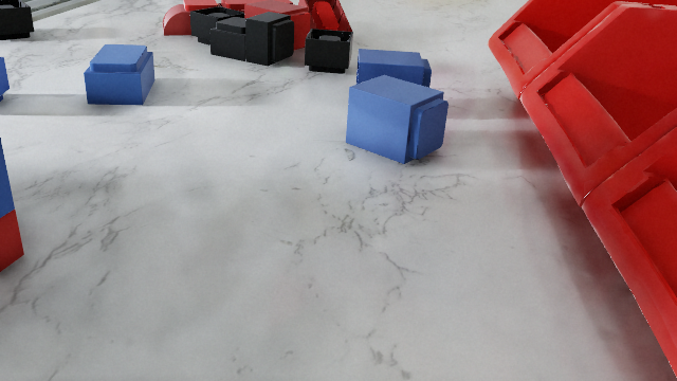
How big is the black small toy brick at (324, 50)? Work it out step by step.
Physical span ≈ 3.3 cm
Opposite edges: (304, 49), (351, 53)
Span in the image = √((351 − 304)² + (53 − 49)²) = 47 px
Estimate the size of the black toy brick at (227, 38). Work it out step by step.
Physical span ≈ 2.9 cm
Opposite edges: (227, 19), (227, 58)
Span in the image = 58 − 19 = 39 px
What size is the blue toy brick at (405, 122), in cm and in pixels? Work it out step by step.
Physical span ≈ 5.2 cm
Opposite edges: (348, 106), (444, 133)
Span in the image = √((444 − 348)² + (133 − 106)²) = 100 px
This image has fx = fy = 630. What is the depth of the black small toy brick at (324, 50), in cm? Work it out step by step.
Distance from the camera = focal length × physical span ÷ span in the image = 630 × 3.3 ÷ 47 = 44.2 cm
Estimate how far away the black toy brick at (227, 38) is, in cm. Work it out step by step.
Distance from the camera = focal length × physical span ÷ span in the image = 630 × 2.9 ÷ 39 = 46.8 cm
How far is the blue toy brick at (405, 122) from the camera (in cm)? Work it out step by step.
Distance from the camera = focal length × physical span ÷ span in the image = 630 × 5.2 ÷ 100 = 32.8 cm
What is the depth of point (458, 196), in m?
0.29
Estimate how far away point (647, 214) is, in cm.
20.4
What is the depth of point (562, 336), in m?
0.21
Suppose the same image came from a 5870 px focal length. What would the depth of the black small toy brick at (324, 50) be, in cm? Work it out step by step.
Distance from the camera = focal length × physical span ÷ span in the image = 5870 × 3.3 ÷ 47 = 412.1 cm
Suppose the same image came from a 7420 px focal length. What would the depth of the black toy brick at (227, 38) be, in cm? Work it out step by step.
Distance from the camera = focal length × physical span ÷ span in the image = 7420 × 2.9 ÷ 39 = 551.7 cm
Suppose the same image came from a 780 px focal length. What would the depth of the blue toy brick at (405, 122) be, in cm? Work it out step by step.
Distance from the camera = focal length × physical span ÷ span in the image = 780 × 5.2 ÷ 100 = 40.6 cm
